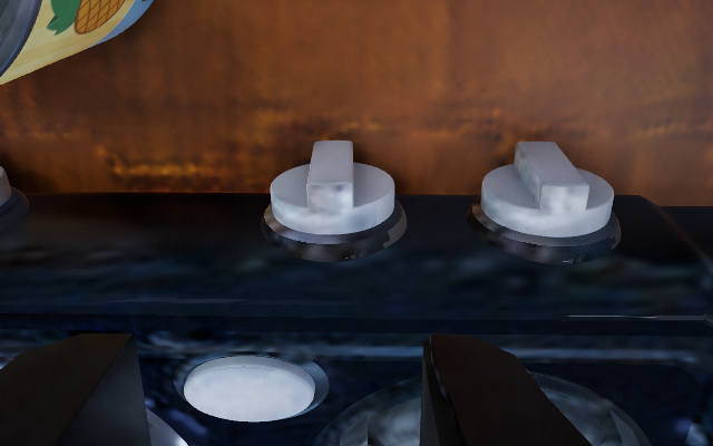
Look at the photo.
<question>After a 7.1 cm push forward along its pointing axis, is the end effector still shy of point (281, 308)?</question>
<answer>no</answer>
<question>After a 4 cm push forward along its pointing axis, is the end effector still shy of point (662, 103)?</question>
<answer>yes</answer>
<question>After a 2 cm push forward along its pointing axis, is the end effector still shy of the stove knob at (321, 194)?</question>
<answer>yes</answer>
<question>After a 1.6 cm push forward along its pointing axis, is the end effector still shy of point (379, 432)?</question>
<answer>yes</answer>
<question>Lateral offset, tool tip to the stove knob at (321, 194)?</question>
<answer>right by 0.4 cm</answer>
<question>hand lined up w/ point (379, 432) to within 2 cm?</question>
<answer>no</answer>
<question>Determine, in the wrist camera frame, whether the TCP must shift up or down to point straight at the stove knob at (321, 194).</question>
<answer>up</answer>
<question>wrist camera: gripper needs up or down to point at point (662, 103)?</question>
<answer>up</answer>
